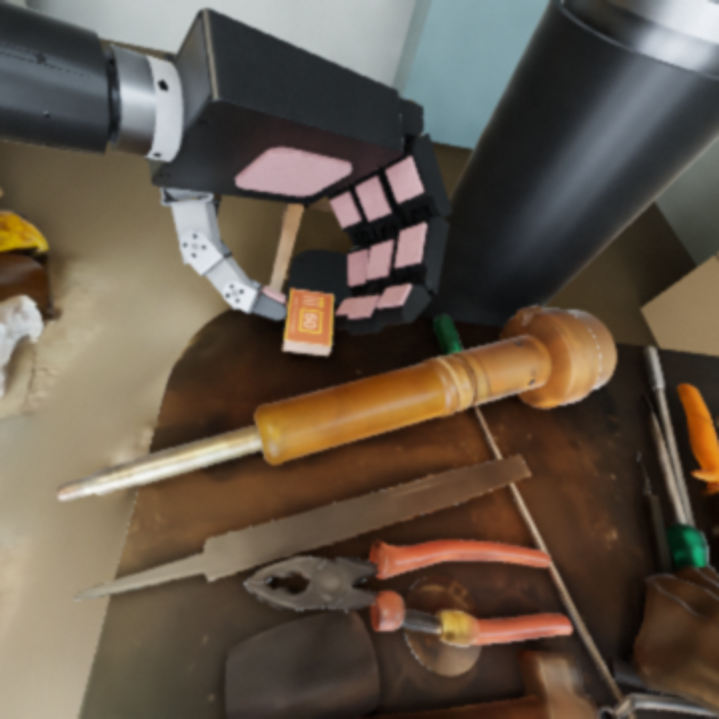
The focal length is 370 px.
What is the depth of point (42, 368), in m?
1.078
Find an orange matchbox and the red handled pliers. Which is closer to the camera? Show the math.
Orange matchbox: at (314, 332), depth ≈ 31.5 cm
Red handled pliers: at (342, 596), depth ≈ 23.3 cm
Depths: 23.3 < 31.5
Answer: red handled pliers
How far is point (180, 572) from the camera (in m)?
0.236
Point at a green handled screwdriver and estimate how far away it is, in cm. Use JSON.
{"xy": [692, 542], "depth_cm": 27.9}
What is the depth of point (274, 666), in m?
0.218
